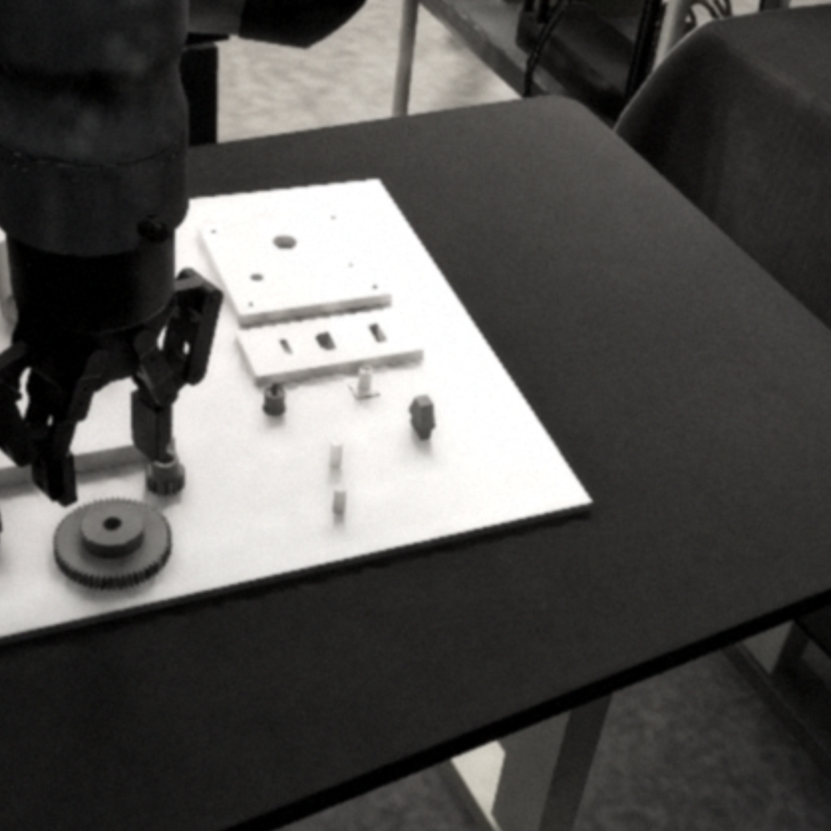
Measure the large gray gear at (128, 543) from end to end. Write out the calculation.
True size ≈ 6.3 cm
Edge pixels: (54, 543), (172, 543)
Size in pixels = 172 − 54 = 118 px
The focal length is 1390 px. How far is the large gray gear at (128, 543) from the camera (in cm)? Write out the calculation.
Distance = focal length × true size / size in pixels = 1390 × 6.3 / 118 = 74.2 cm
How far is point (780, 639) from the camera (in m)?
1.75
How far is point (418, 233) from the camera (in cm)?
107.7
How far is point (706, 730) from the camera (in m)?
1.75
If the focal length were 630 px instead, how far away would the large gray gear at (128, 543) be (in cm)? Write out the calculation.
Distance = focal length × true size / size in pixels = 630 × 6.3 / 118 = 33.6 cm
